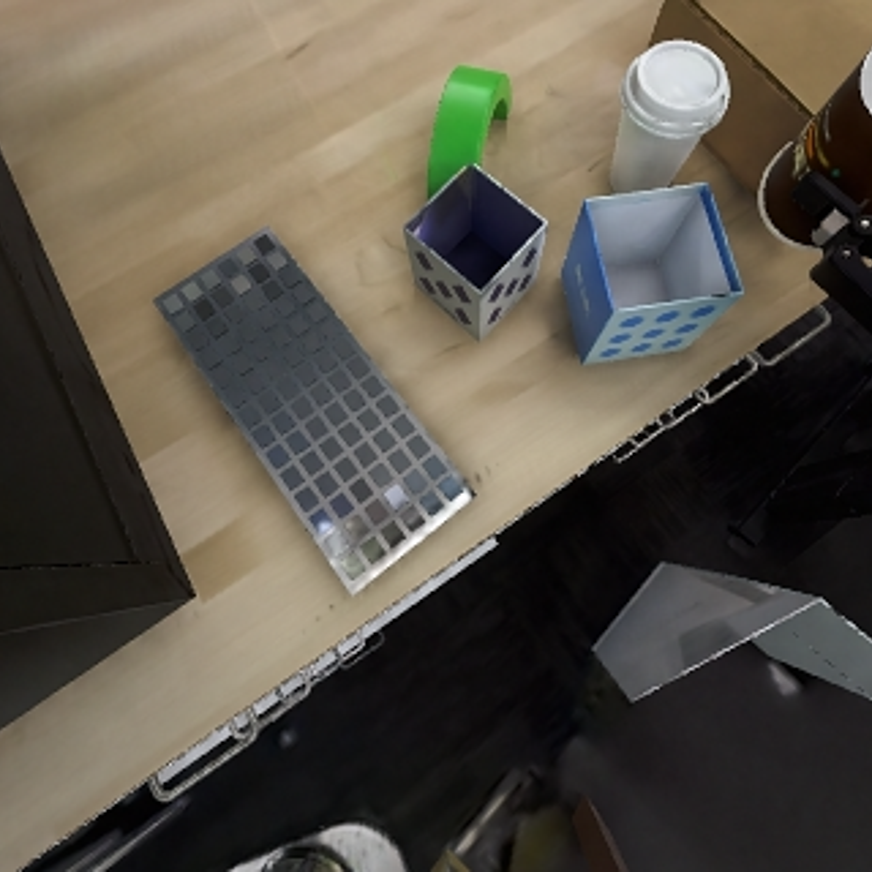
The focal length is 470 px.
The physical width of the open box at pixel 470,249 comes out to 4 inches.
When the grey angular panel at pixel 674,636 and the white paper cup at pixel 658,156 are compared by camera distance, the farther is the grey angular panel.
